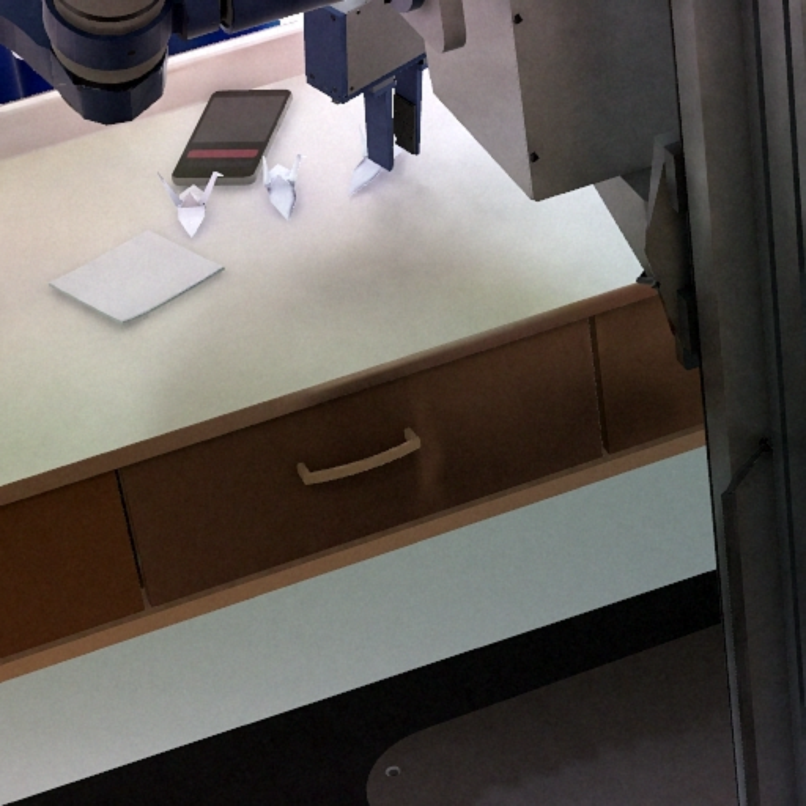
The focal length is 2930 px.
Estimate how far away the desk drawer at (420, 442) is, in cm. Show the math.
Real size: about 38.5 cm
Opposite edges: (134, 538), (594, 384)
Size in pixels = sqrt((594 - 134)^2 + (538 - 384)^2) = 485 px
Distance = focal length * real size / size in pixels = 2930 * 38.5 / 485 = 232.6 cm
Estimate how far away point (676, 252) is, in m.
1.853
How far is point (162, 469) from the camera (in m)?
2.207
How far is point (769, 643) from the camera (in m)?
1.984
